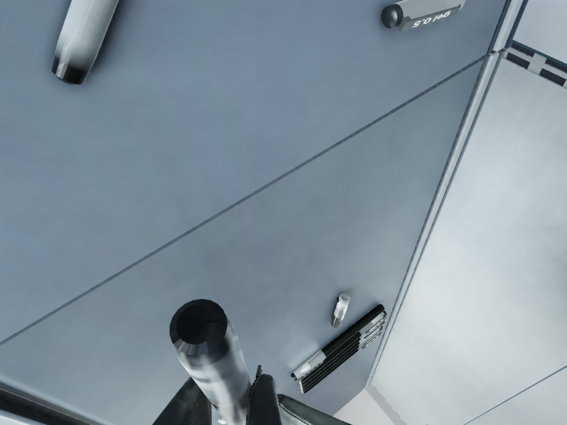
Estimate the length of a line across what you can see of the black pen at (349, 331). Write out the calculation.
Actual size ≈ 9.8 cm
Edge pixels: (324, 353), (383, 305)
Apparent size = √((383 − 324)² + (353 − 305)²) = 76 px
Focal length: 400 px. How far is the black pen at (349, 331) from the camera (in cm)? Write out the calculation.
Distance from the camera = focal length × actual size ÷ apparent size = 400 × 9.8 ÷ 76 = 51.6 cm
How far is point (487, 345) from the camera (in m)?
0.481
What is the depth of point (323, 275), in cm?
34.5
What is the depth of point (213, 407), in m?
0.394
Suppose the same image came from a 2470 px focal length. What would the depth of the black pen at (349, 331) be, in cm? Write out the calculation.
Distance from the camera = focal length × actual size ÷ apparent size = 2470 × 9.8 ÷ 76 = 318.5 cm
